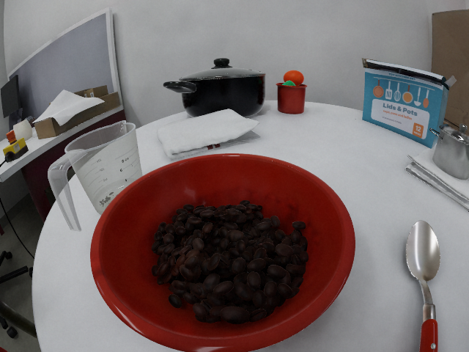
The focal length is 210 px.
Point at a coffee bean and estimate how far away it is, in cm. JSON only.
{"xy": [253, 267], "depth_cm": 11.8}
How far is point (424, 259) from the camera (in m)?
0.118
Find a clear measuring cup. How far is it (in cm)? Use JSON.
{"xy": [116, 167], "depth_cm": 17.3}
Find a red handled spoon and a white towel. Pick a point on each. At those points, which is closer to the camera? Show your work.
Red handled spoon: at (416, 254), depth ≈ 12.5 cm
White towel: at (179, 134), depth ≈ 37.7 cm
Comparison: 12.5 < 37.7
Answer: red handled spoon
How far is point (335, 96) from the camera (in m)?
0.874
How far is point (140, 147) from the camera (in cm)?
37.8
